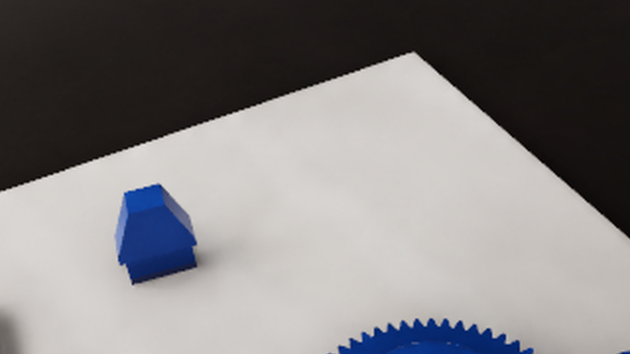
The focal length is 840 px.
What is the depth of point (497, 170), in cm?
24.5
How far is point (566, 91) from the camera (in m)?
0.281
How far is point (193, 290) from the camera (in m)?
0.225
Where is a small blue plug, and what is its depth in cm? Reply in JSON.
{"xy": [142, 246], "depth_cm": 22.1}
